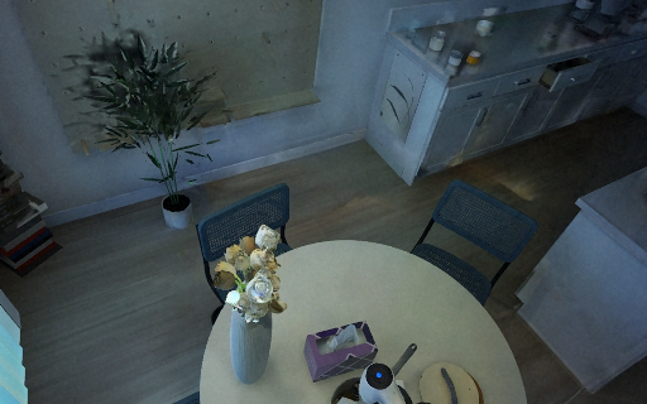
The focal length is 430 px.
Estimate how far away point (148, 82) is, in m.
2.040
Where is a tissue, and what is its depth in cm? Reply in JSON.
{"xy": [349, 333], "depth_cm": 145.6}
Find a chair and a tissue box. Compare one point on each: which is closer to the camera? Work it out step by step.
Chair: pixel (488, 288), depth ≈ 221.4 cm
Tissue box: pixel (325, 364), depth ≈ 138.9 cm
Compare the depths: 138.9 < 221.4
Closer: tissue box
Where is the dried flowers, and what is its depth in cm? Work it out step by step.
Location: (240, 258)
Edge pixels: (244, 237), (252, 320)
Span in the image = √((252 − 244)² + (320 − 237)²) = 83 px
Actual span ≈ 21.1 cm
Distance = focal length × actual span ÷ span in the image = 430 × 21.1 ÷ 83 = 109.3 cm
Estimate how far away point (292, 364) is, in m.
1.502
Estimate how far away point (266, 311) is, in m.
1.018
